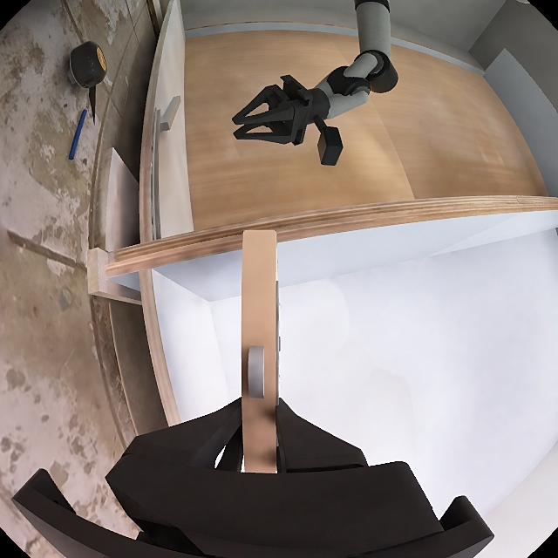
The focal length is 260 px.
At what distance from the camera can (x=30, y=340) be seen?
0.126 m

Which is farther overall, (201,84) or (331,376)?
(201,84)

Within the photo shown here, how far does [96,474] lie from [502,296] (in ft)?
4.037

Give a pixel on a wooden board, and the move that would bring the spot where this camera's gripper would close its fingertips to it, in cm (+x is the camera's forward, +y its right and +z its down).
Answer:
(262, 323), offset (-1.5, 0.2, -4.8)

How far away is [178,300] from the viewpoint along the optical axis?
347 mm

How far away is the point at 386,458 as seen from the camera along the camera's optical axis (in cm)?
60.5

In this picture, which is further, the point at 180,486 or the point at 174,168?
the point at 174,168

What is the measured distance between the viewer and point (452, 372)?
0.677 metres

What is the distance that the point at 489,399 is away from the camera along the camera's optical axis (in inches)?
26.41

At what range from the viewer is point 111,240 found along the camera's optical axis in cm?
27.1

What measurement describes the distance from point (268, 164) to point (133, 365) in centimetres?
59.6

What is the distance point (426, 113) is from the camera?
808mm

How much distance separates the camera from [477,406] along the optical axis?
26.05 inches

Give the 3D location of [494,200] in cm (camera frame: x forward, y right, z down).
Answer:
(34.9, 40.7, -14.9)

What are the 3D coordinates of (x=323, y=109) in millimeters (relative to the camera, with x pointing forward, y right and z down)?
(321, 67, -252)

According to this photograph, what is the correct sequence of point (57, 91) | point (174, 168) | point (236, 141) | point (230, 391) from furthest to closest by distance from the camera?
point (236, 141), point (230, 391), point (174, 168), point (57, 91)

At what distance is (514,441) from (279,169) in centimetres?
149.9

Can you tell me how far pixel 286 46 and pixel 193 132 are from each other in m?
0.644
